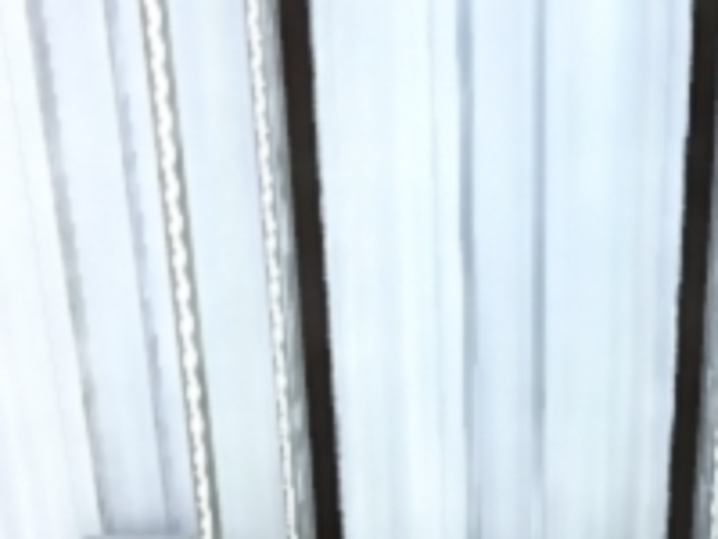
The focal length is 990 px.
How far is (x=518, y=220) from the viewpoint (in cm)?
18.3

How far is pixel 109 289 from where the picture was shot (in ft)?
0.65

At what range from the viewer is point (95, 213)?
0.635 feet

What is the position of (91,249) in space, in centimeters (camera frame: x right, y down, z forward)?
(-4.8, -0.4, 19.6)

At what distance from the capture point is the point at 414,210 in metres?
0.18

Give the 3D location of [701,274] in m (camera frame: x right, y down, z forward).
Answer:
(0.070, 0.001, 0.192)

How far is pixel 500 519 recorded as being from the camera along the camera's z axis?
0.662 feet

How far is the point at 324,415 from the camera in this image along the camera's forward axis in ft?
0.69

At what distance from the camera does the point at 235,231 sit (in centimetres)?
19.0

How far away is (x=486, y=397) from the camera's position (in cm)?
19.4

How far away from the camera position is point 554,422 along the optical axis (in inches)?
7.59
